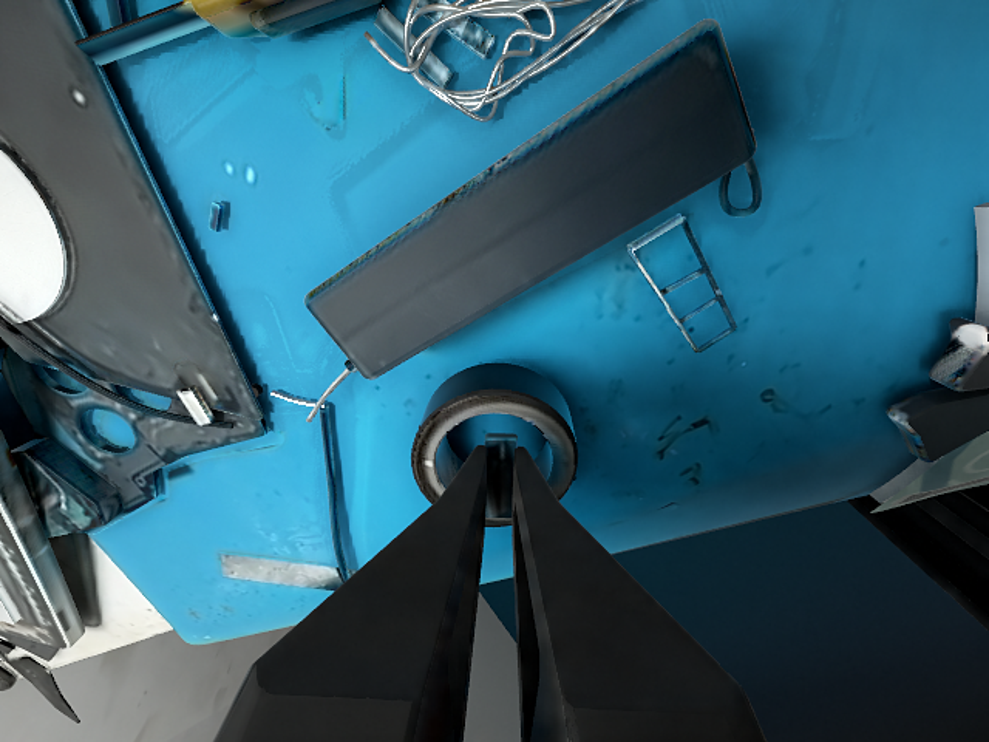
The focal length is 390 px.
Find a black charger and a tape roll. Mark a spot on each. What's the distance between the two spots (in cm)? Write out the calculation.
Black charger: at (504, 248), depth ≈ 7.8 cm
Tape roll: at (461, 390), depth ≈ 11.2 cm
Difference across the image ≈ 3.3 cm
Depth difference = 11.2 - 7.8 = 3.4 cm
Total distance = √(difference across the image² + depth difference²) = √(3.3² + 3.4²) = 4.7 cm
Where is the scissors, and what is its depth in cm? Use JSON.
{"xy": [944, 427], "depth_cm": 11.4}
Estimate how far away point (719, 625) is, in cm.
132.2
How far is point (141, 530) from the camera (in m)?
0.166
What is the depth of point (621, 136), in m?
0.070
